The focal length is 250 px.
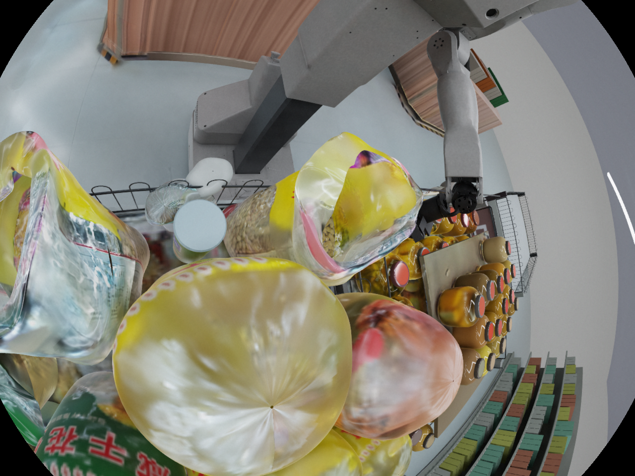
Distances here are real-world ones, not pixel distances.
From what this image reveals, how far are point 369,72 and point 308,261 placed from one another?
1.619 ft

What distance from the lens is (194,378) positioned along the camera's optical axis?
0.483ft

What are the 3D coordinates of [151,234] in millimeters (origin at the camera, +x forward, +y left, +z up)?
(441, 354, 8)

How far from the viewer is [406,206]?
411mm

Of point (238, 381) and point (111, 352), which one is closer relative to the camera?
point (238, 381)

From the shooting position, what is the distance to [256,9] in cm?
93.6

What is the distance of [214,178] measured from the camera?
1.343ft

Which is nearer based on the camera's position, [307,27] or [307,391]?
[307,391]

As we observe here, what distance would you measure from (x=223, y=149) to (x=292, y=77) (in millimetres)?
603

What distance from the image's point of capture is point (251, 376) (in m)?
0.164

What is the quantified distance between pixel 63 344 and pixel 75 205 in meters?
0.165

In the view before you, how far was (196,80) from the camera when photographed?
47.25 inches

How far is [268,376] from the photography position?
0.554 feet

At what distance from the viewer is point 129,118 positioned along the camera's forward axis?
3.124 feet

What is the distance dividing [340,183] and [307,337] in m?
0.206

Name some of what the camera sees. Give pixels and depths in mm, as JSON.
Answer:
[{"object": "pale yellow sack", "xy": [184, 329], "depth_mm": 166}, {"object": "fruit jar", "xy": [450, 304], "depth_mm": 628}]

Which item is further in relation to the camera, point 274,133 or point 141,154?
point 141,154

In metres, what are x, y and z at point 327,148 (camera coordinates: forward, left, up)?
(0.341, -0.014, 0.131)
